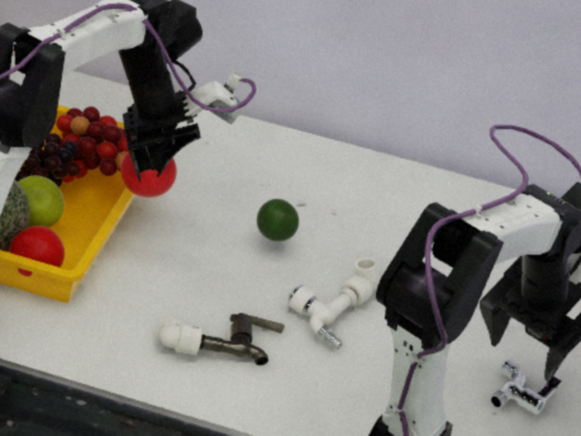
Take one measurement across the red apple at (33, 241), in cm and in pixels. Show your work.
Physical span: about 6.9 cm
Opposite edges: (15, 236), (64, 250)
Apparent span = sqrt((64 - 15)^2 + (250 - 236)^2) = 51 px
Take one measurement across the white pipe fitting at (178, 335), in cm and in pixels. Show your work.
Physical span: about 6.3 cm
Opposite edges: (156, 327), (200, 343)
Apparent span = sqrt((200 - 156)^2 + (343 - 327)^2) = 47 px
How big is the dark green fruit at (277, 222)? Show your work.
Physical span: about 6.1 cm
Opposite edges: (277, 199), (277, 242)
Apparent span = 242 - 199 = 43 px
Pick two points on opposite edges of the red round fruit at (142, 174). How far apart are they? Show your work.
Physical span: about 7.5 cm
Opposite edges: (120, 172), (174, 179)
Apparent span = sqrt((174 - 120)^2 + (179 - 172)^2) = 54 px
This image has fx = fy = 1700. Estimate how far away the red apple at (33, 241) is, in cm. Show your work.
Depth = focal length * physical span / apparent span = 1700 * 6.9 / 51 = 230.0 cm
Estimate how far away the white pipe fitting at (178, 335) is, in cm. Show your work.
Depth = focal length * physical span / apparent span = 1700 * 6.3 / 47 = 227.9 cm
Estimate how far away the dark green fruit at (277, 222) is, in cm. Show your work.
Depth = focal length * physical span / apparent span = 1700 * 6.1 / 43 = 241.2 cm
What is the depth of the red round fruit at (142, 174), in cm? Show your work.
Depth = focal length * physical span / apparent span = 1700 * 7.5 / 54 = 236.1 cm
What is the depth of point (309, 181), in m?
2.629
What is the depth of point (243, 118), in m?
2.749
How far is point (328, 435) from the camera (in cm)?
217.7
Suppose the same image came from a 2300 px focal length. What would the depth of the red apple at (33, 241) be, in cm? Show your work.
Depth = focal length * physical span / apparent span = 2300 * 6.9 / 51 = 311.2 cm
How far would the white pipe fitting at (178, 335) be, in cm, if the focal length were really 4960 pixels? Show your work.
Depth = focal length * physical span / apparent span = 4960 * 6.3 / 47 = 664.9 cm
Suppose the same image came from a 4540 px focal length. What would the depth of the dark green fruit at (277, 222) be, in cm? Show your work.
Depth = focal length * physical span / apparent span = 4540 * 6.1 / 43 = 644.0 cm
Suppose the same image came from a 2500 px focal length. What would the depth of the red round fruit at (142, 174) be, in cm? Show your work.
Depth = focal length * physical span / apparent span = 2500 * 7.5 / 54 = 347.2 cm
